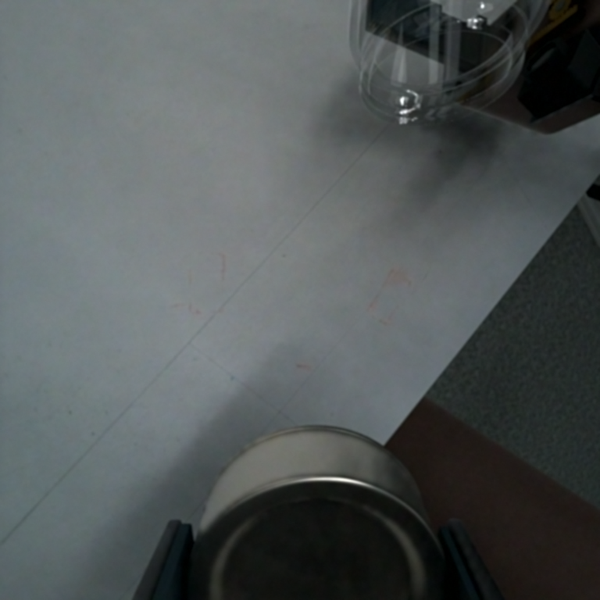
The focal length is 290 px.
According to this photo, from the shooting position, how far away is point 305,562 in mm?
80

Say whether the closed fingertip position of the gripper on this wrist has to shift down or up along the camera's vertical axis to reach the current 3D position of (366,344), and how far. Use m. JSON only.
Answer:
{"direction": "up", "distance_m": 0.038}

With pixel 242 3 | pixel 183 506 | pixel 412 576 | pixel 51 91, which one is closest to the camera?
pixel 412 576

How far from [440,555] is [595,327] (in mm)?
1740

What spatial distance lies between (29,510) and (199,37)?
330 millimetres

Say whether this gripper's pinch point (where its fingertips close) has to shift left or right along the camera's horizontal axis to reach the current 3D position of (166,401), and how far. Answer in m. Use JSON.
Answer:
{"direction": "left", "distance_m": 0.101}

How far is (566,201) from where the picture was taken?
300mm

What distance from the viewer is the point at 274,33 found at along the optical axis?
199 millimetres

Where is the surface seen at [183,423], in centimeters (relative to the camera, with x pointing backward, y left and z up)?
(-21.8, 8.7, -9.2)

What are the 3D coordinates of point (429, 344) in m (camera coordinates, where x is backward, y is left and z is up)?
(-0.274, -0.121, -0.041)

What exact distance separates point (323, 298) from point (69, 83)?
0.209 metres

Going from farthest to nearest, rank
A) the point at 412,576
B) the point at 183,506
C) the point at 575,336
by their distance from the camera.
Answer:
1. the point at 575,336
2. the point at 183,506
3. the point at 412,576

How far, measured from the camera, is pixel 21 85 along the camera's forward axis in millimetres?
165

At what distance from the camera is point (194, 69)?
7.42 inches

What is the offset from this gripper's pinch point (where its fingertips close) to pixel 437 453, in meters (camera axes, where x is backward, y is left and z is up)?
(-0.332, -0.193, -0.145)

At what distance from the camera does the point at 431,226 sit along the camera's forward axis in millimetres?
257

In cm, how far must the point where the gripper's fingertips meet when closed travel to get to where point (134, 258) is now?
18.5

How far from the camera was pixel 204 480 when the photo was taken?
0.229m

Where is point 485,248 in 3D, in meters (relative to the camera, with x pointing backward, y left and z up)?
(-0.278, -0.176, 0.049)

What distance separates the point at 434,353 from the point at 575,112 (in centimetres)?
20.2

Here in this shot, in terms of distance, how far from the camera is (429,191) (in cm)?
25.2

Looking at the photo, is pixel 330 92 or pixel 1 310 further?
pixel 330 92

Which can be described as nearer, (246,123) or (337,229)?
(246,123)

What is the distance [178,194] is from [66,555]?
0.265 metres

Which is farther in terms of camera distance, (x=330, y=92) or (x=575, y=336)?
(x=575, y=336)

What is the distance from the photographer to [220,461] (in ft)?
0.756

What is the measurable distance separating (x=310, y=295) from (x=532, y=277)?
1261mm
